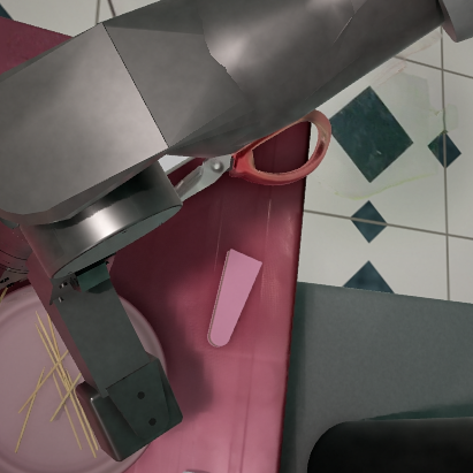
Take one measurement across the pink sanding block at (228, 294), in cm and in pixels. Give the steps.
Physical size ≈ 7.8 cm
Edge pixels: (208, 341), (245, 255)
Size in pixels = sqrt((245 - 208)^2 + (341 - 255)^2) = 94 px
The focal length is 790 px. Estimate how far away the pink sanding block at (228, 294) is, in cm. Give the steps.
Depth = focal length * physical size / size in pixels = 790 * 7.8 / 94 = 65.6 cm
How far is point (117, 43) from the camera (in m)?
0.29
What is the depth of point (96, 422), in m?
0.43
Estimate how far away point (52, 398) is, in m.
0.58
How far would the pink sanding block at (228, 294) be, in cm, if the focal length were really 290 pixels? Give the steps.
Depth = focal length * physical size / size in pixels = 290 * 7.8 / 94 = 24.1 cm
